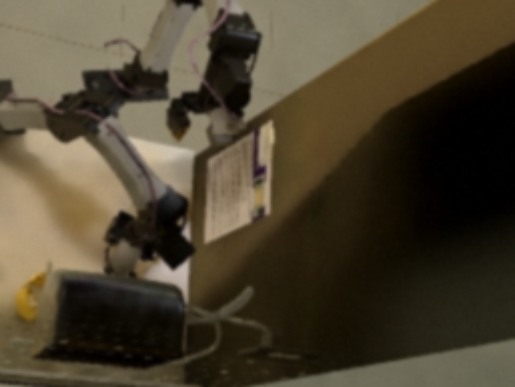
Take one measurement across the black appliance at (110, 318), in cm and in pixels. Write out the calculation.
Actual span ≈ 25.0 cm
Edge pixels: (38, 312), (184, 326)
Span in the image = √((184 - 38)² + (326 - 312)²) = 147 px
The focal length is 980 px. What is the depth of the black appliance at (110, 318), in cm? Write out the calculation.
Distance from the camera = focal length × actual span / span in the image = 980 × 25.0 / 147 = 166.7 cm
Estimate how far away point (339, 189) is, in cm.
179.0
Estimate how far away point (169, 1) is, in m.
2.067
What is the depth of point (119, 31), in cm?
339.0
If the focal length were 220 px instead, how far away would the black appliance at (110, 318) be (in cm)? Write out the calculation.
Distance from the camera = focal length × actual span / span in the image = 220 × 25.0 / 147 = 37.4 cm
